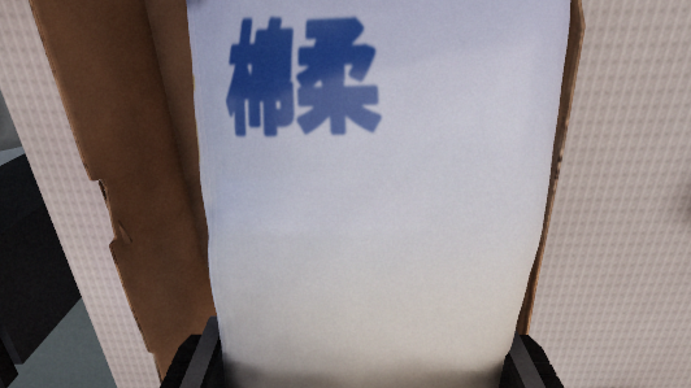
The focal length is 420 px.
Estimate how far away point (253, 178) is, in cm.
9.4
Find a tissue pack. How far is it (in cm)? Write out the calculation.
Location: (359, 195)
Edge pixels: (209, 232), (545, 205)
Span in the image = √((545 − 209)² + (232 − 205)²) = 337 px
True span ≈ 7.8 cm
Depth = focal length × true span ÷ span in the image = 420 × 7.8 ÷ 337 = 9.7 cm
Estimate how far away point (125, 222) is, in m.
0.26
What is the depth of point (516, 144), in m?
0.09
